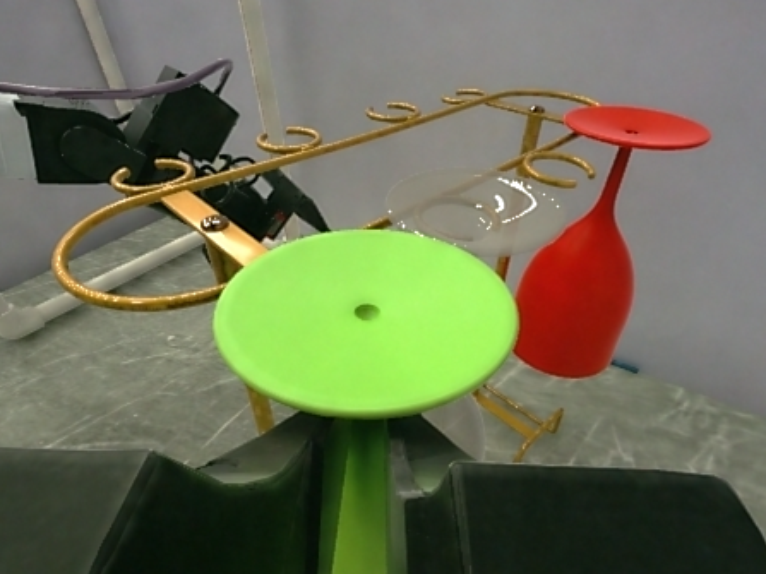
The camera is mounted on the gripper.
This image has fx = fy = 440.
Measured from the fingertips, the gold wine glass rack at pixel (x=189, y=208) is 10.2 cm away.
Depth-wise, along the approach, the red wine glass at pixel (x=580, y=336) lies in front of the fingers by 11.5 cm.
To be in line with the red wine glass at pixel (x=580, y=336), the fingertips should slide 13.6 cm to the right.
The gap from the gripper tips to the clear wine glass at pixel (x=502, y=215) is around 7.6 cm.
